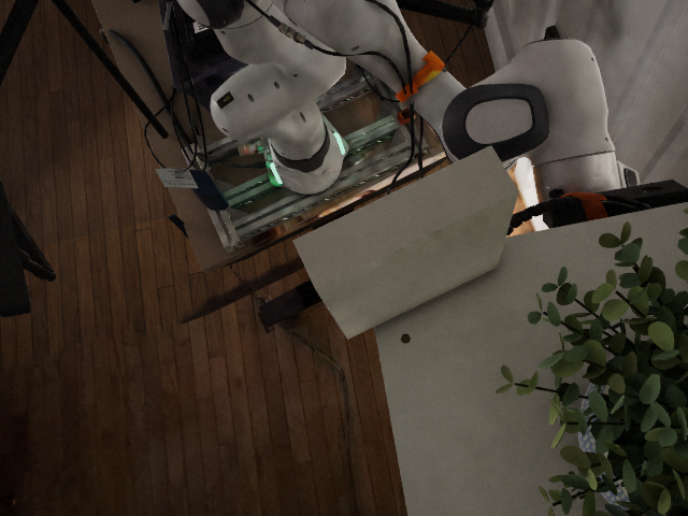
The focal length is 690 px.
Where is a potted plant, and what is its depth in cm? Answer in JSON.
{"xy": [616, 425], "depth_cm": 38.3}
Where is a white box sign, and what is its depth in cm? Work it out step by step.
Location: (436, 220)
Edges: (317, 291), (517, 194)
Apparent size = √((517 − 317)² + (291 − 194)²) = 222 px
Real size ≈ 14.6 cm
Distance from the camera = focal length × real size / apparent size = 690 × 14.6 / 222 = 45.4 cm
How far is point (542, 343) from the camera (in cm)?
58.8
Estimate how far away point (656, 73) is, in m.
1.17
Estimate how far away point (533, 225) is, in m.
2.25
